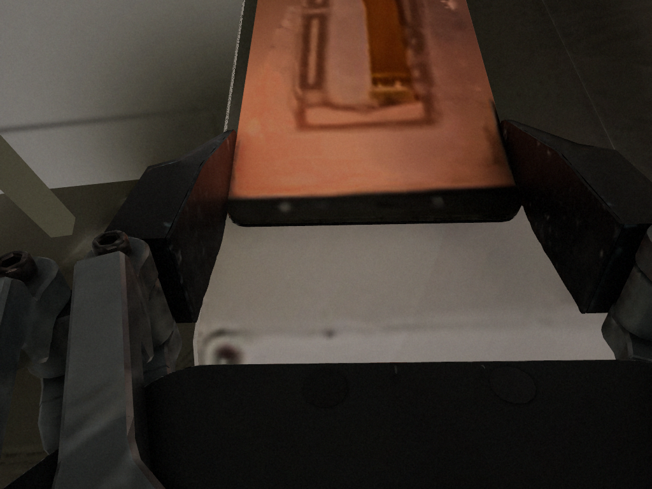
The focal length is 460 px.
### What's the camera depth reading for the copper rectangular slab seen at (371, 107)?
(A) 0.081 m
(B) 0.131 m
B

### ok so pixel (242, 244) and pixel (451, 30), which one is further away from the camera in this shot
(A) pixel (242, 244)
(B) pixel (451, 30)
B

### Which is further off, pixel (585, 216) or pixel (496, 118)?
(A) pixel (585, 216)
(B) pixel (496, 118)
B

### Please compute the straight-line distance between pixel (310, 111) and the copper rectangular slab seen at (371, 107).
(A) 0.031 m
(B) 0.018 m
B

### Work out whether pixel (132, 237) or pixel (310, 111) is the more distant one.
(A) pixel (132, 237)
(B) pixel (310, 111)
B

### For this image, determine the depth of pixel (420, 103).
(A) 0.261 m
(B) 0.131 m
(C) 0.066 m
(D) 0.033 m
B

